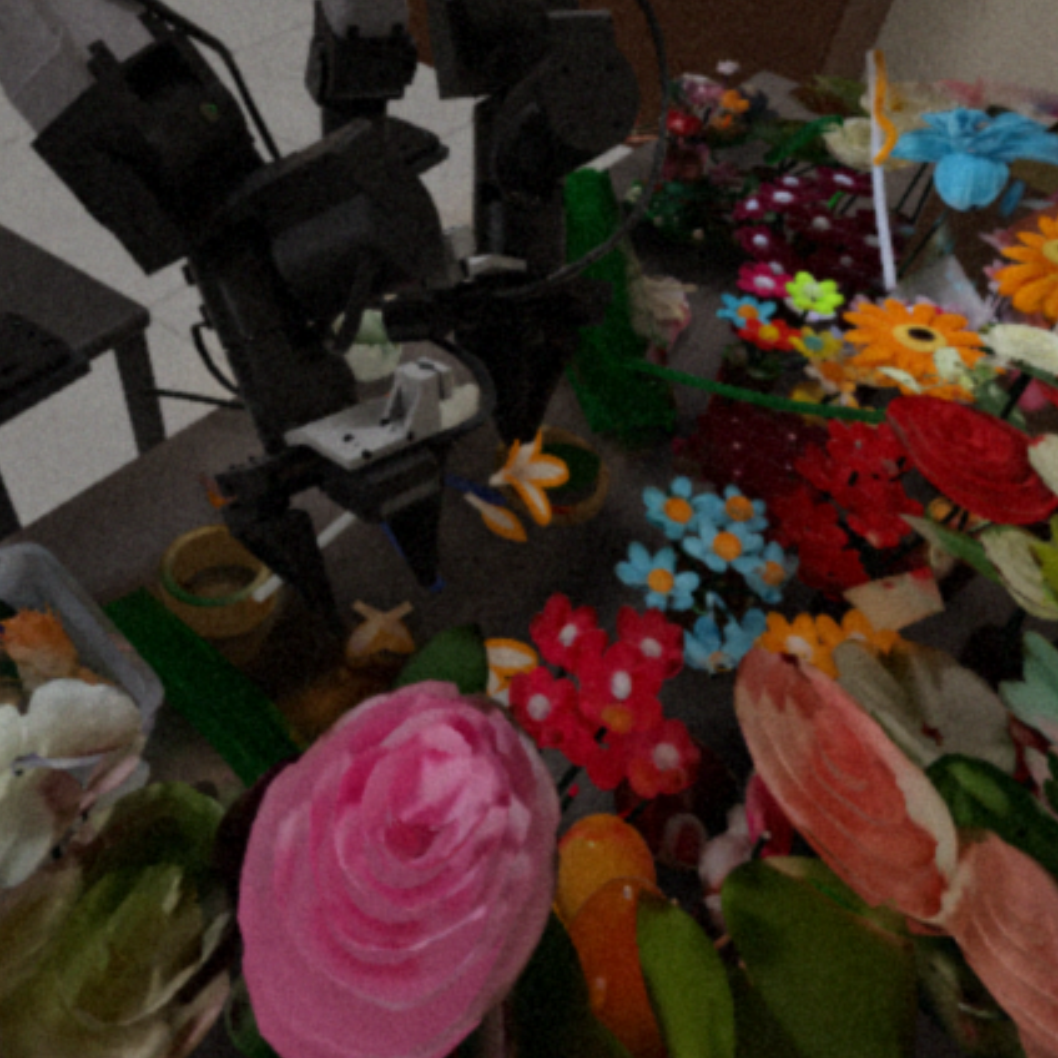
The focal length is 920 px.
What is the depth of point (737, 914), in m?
0.319
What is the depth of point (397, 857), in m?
0.306
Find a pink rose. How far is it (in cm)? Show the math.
Location: (345, 844)
Endpoints: (242, 931), (558, 883)
Apparent size = √((558 − 242)² + (931 − 883)²) = 320 px
True size ≈ 10.6 cm
Depth = focal length × true size ÷ apparent size = 920 × 10.6 ÷ 320 = 30.5 cm
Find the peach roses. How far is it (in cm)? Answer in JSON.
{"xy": [887, 847], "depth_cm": 33.7}
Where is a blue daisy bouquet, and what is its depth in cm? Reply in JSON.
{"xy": [704, 582], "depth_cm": 56.6}
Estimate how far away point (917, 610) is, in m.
0.474
